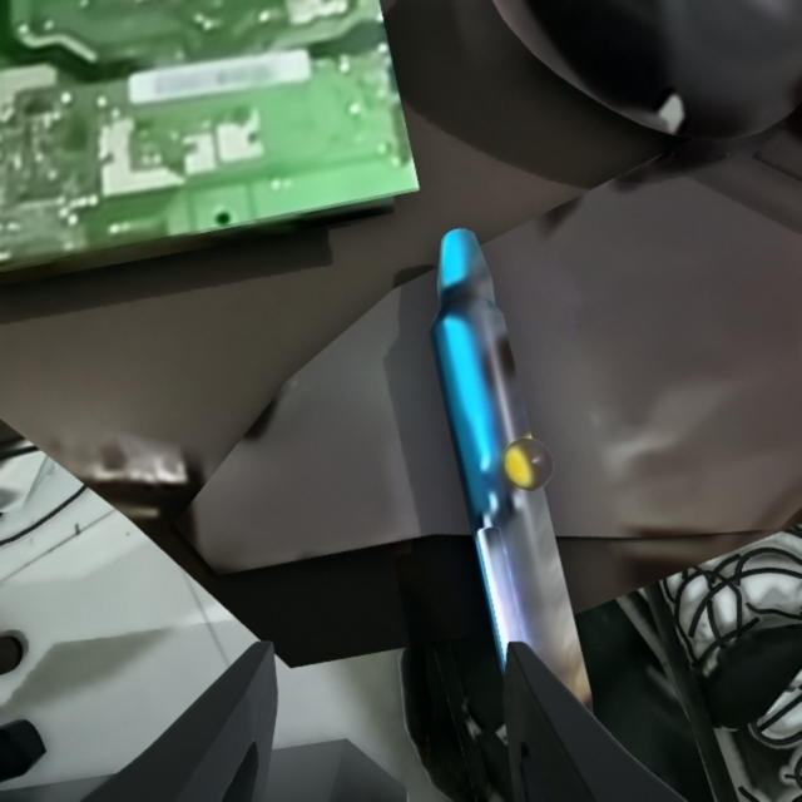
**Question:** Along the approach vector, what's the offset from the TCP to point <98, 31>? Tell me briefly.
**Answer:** I'd say 120 mm.

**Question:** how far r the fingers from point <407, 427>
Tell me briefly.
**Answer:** That's about 80 mm.

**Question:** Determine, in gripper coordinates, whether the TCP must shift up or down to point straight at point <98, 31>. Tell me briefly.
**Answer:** You'd move up.

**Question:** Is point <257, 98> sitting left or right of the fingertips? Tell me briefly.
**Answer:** Left, I think.

